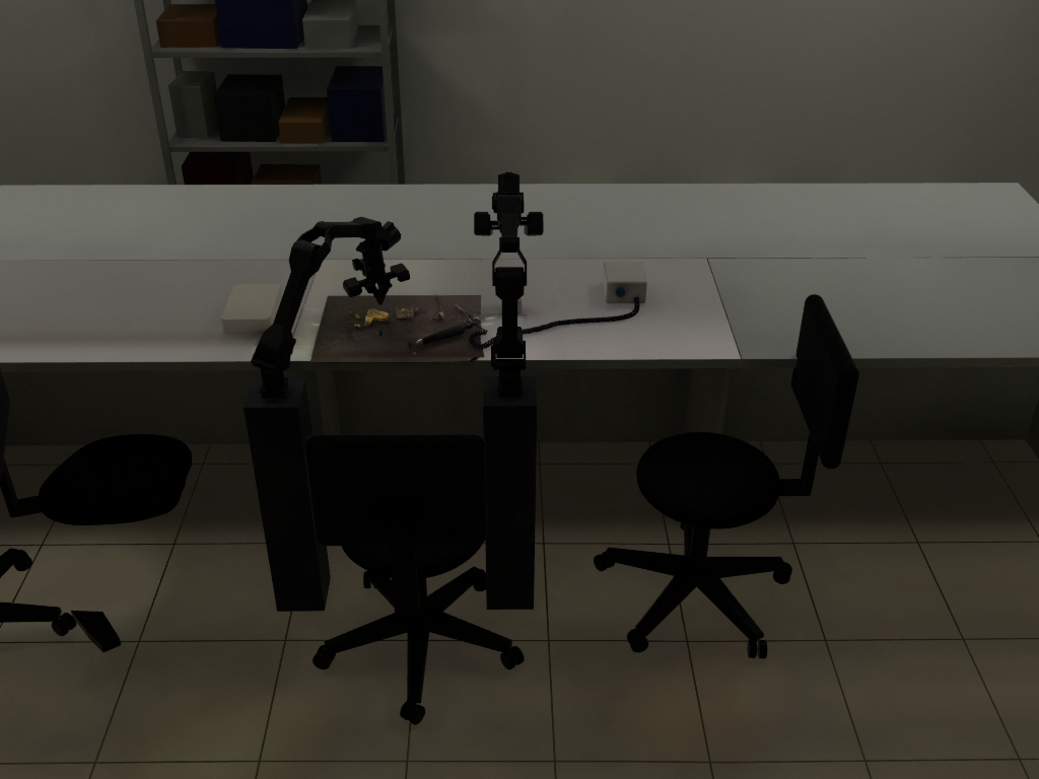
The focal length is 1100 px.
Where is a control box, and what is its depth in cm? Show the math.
Position in the image: (633, 284)
Opposite edges: (602, 281), (647, 281)
Size in pixels = 647 − 602 = 45 px
Physical size ≈ 14.0 cm
Distance from the camera = focal length × physical size / size in pixels = 1100 × 14.0 / 45 = 342.2 cm
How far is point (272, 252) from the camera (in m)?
3.584
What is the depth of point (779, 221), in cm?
379.2
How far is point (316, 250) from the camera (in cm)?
283.6
